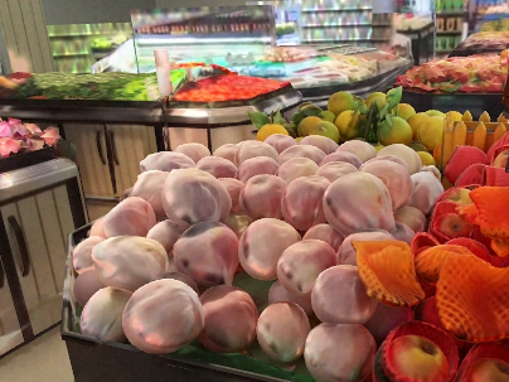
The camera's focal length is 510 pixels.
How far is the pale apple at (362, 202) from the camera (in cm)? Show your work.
Real span ~ 9.6 cm
Endpoints: (323, 207), (391, 199)
Apparent span = sqrt((391 - 323)**2 + (207 - 199)**2) = 68 px
Depth = focal length * real span / apparent span = 510 * 9.6 / 68 = 72.0 cm
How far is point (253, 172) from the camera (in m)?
0.904
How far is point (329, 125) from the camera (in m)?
1.307
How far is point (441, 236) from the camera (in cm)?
72.5
